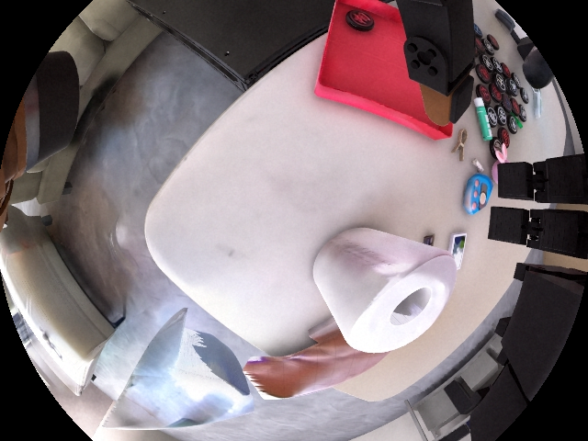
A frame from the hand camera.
How far away does the green glue stick seen at (486,132) sit from the point where this was shot?
a: 22.1 centimeters
b: 33.8 centimeters
c: 51.4 centimeters
d: 78.4 centimeters
a
How far away does the white paper roll seen at (367,281) sit from the point where this was shot?
a: 16.0 centimeters
b: 7.6 centimeters
c: 3.6 centimeters
a
How far away does the blue gadget seen at (476,183) sit from the point where this was shot?
a: 23.7 centimeters
b: 43.5 centimeters
c: 12.9 centimeters
a
How far away does the pinkish-brown pouch seen at (325,363) sit from the point where this was shot?
a: 40.8 centimeters
b: 24.5 centimeters
c: 68.1 centimeters
b
How far away does the point at (310,31) sit from the point where this was shot?
a: 82.8 centimeters
b: 45.8 centimeters
c: 25.3 centimeters
c
How far away does the point at (344,47) sit from the point where this was shot?
a: 74.6 centimeters
b: 20.5 centimeters
c: 39.1 centimeters
d: 142.4 centimeters
b
What is the range offset of the point at (283,1) behind the point at (407,294)?
a: 8.6 centimeters
b: 15.5 centimeters
a
